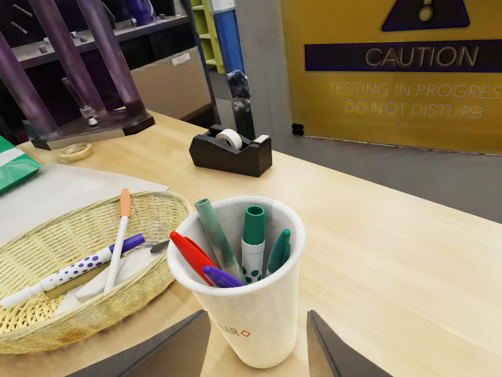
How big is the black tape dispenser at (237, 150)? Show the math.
Physical span ~ 14.0 cm
Edge pixels: (191, 142), (272, 157)
Apparent span = sqrt((272 - 191)**2 + (157 - 142)**2) = 82 px
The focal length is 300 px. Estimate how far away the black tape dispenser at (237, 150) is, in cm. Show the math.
Depth = focal length * physical span / apparent span = 300 * 14.0 / 82 = 51.2 cm
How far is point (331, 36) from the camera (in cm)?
101.0
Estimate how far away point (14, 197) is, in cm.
52.6
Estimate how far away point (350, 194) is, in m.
0.448
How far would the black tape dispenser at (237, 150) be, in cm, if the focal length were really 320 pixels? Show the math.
Depth = focal length * physical span / apparent span = 320 * 14.0 / 82 = 54.6 cm
